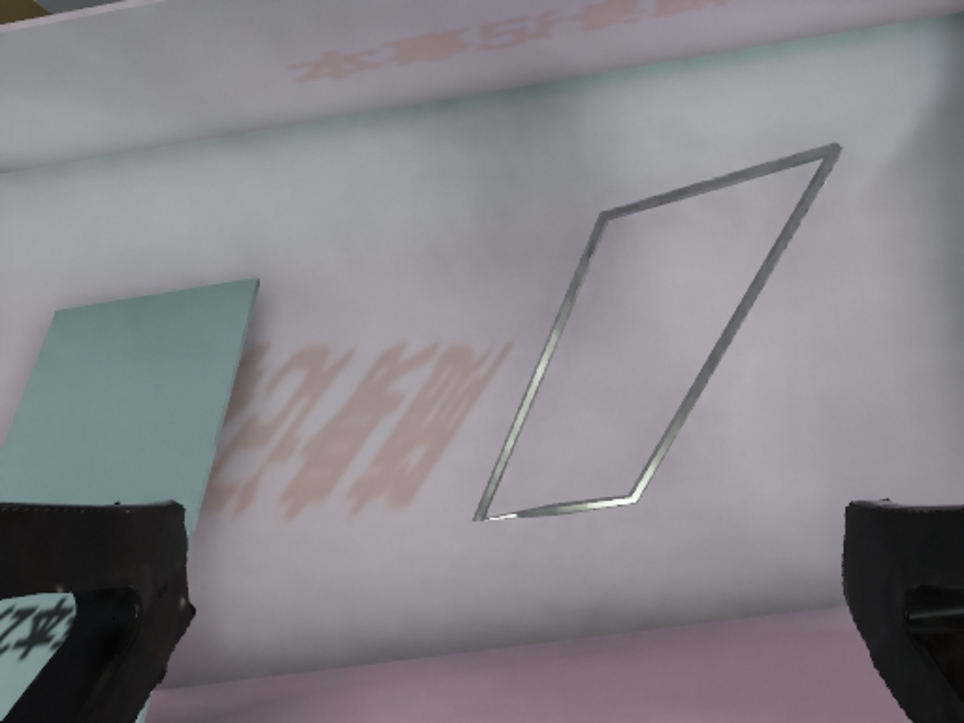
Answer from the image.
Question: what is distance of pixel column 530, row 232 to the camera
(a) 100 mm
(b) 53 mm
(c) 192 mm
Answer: c

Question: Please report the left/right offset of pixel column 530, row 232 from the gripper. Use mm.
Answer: Right: 9 mm

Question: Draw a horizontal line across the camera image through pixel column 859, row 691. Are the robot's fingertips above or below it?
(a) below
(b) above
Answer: b

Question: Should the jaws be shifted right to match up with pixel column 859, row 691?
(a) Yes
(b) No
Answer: a

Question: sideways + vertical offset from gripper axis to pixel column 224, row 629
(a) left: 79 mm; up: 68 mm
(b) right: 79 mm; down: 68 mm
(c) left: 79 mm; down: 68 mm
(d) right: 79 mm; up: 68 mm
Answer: c

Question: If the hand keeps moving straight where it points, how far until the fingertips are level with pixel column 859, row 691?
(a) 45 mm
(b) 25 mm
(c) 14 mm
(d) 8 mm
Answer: a

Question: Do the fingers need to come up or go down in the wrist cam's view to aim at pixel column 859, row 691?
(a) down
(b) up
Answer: a

